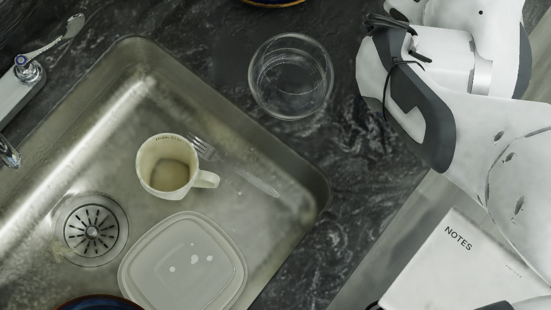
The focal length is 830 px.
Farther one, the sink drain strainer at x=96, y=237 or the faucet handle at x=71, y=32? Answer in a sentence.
In this photo, of the sink drain strainer at x=96, y=237 and the faucet handle at x=71, y=32, the more distant one is the sink drain strainer.
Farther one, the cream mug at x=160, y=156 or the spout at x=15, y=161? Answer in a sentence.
In this photo, of the cream mug at x=160, y=156 and the spout at x=15, y=161, the more distant one is the cream mug.
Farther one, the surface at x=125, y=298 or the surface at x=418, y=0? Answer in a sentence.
In this photo, of the surface at x=125, y=298 and the surface at x=418, y=0, the more distant one is the surface at x=125, y=298.
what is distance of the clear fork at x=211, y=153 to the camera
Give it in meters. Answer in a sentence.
The estimated depth of the clear fork at x=211, y=153 from the camera is 1.35 meters.
